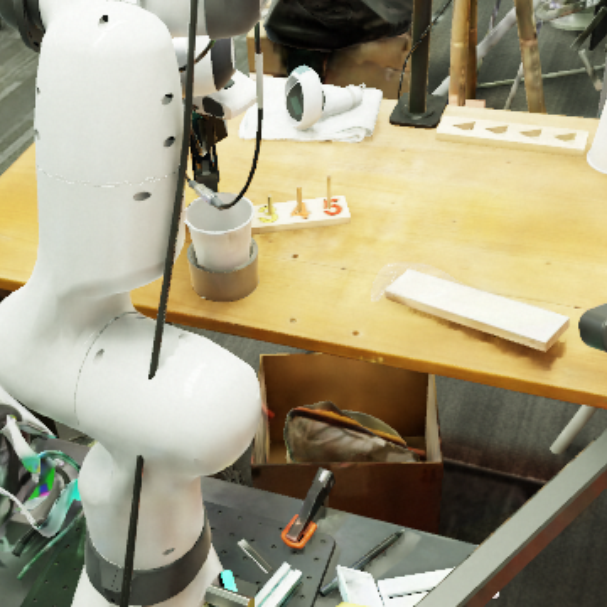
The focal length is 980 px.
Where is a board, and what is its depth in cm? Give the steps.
Pixel: (418, 292)
Endpoints: (376, 275), (564, 331)
Span in the image = √((564 - 376)² + (331 - 275)²) = 196 px
True span ≈ 24.3 cm
Depth = focal length · true span / span in the image = 980 · 24.3 / 196 = 121.5 cm
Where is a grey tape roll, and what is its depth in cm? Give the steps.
Pixel: (233, 279)
Endpoints: (190, 274), (257, 268)
Span in the image = √((257 - 190)² + (274 - 268)²) = 67 px
True span ≈ 8.6 cm
Depth = focal length · true span / span in the image = 980 · 8.6 / 67 = 125.8 cm
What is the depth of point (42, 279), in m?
0.742
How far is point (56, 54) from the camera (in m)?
0.650
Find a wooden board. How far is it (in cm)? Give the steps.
Pixel: (550, 144)
Endpoints: (438, 128), (586, 144)
Span in the image = √((586 - 438)² + (144 - 128)²) = 149 px
True span ≈ 21.1 cm
Depth = focal length · true span / span in the image = 980 · 21.1 / 149 = 138.8 cm
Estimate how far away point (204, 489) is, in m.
1.188
